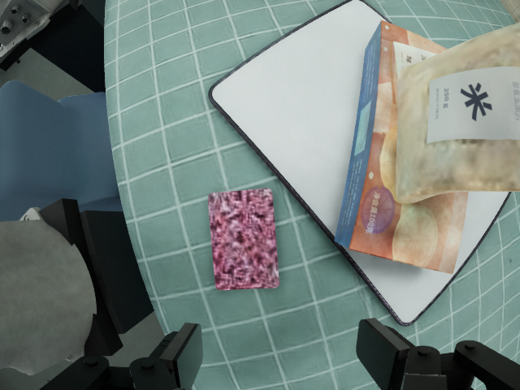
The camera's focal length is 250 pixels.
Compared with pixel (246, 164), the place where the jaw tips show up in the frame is lower.
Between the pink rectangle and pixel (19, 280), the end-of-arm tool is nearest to the pink rectangle.
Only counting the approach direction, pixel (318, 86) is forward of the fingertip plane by 9.1 centimeters.
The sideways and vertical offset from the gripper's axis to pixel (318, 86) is 4.4 centimeters to the right and 17.8 centimeters up.
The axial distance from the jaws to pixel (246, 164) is 10.2 centimeters.
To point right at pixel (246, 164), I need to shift 2.2 centimeters to the left and 10.6 centimeters up.
